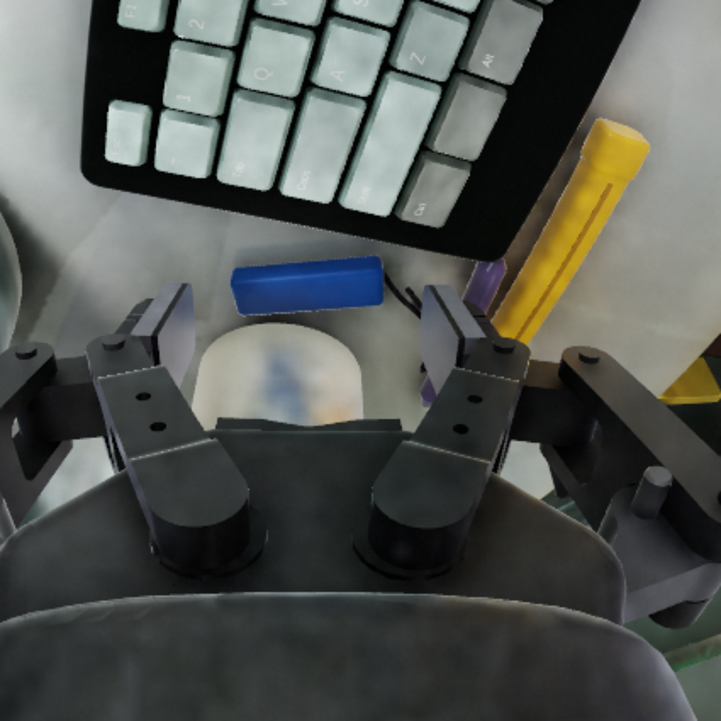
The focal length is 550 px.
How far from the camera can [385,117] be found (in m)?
0.119

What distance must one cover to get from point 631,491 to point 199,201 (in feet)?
0.398

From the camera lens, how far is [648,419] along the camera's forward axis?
0.295 feet

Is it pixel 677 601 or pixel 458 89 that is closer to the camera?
pixel 677 601

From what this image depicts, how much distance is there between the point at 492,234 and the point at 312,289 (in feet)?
0.190

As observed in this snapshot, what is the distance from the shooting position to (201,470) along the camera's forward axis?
65 mm

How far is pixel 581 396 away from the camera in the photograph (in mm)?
104

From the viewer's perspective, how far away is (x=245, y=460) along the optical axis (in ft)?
0.263

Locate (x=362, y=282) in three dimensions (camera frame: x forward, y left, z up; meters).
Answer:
(0.168, -0.001, 0.024)

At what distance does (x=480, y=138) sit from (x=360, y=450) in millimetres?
85

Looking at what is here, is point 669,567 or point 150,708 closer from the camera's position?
point 150,708

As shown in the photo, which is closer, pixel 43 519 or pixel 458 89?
pixel 43 519

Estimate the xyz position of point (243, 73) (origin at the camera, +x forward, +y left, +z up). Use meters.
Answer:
(0.106, 0.025, 0.062)

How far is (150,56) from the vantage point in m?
0.102

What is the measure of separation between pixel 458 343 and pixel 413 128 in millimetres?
52

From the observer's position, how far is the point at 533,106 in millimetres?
123

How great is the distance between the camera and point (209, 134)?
0.383 ft
